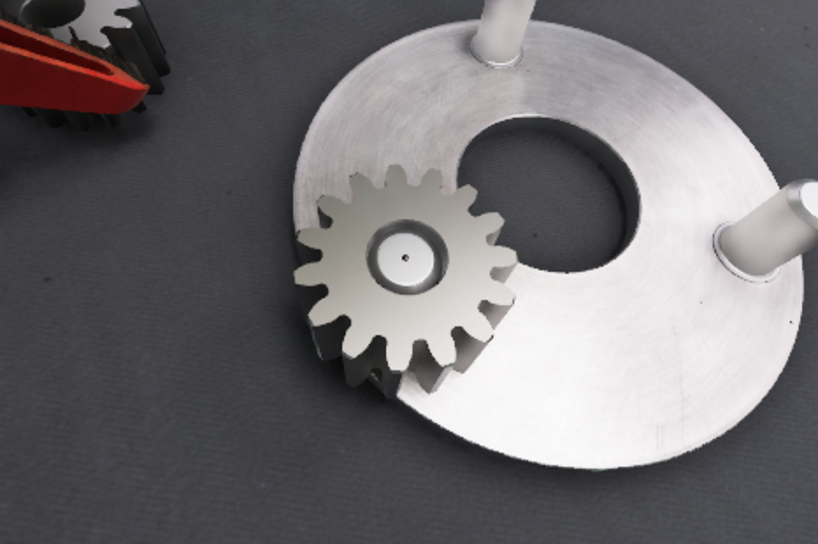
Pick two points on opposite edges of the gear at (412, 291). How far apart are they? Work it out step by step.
Real size ≈ 3.9 cm
Opposite edges: (372, 184), (445, 379)
Size in the image = √((445 - 372)² + (379 - 184)²) = 208 px
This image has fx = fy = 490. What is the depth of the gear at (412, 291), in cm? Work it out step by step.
Distance = focal length × real size / size in the image = 490 × 3.9 / 208 = 9.2 cm
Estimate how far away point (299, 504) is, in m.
0.100
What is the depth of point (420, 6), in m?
0.182
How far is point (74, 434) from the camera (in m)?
0.103
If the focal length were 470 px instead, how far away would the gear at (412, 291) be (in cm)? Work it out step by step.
Distance = focal length × real size / size in the image = 470 × 3.9 / 208 = 8.8 cm
